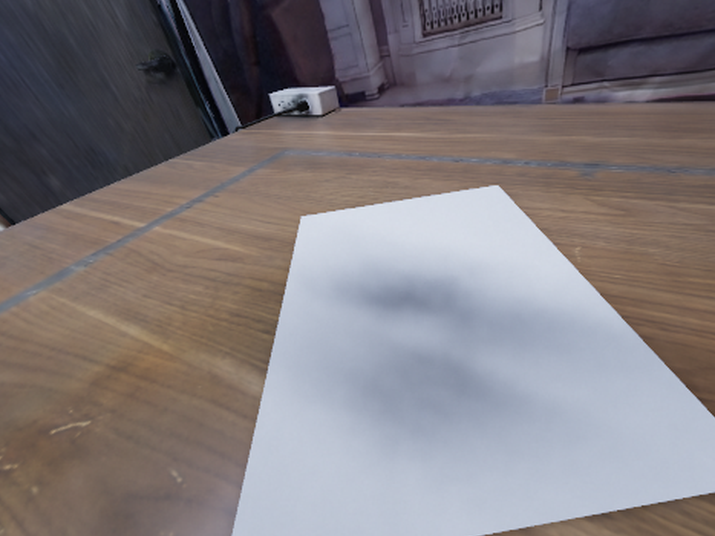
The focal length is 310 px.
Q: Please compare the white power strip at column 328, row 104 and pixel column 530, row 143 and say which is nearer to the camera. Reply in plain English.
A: Looks like pixel column 530, row 143.
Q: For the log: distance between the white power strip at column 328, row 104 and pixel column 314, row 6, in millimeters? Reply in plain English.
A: Best guess: 173 millimetres.
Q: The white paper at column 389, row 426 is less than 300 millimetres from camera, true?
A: yes
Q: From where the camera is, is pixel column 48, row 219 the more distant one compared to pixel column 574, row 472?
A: yes
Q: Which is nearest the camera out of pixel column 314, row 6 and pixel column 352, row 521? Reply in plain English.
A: I'd say pixel column 352, row 521.
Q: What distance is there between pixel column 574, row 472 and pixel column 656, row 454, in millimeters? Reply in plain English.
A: Somewhere around 36 millimetres.
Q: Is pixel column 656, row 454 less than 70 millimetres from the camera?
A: no
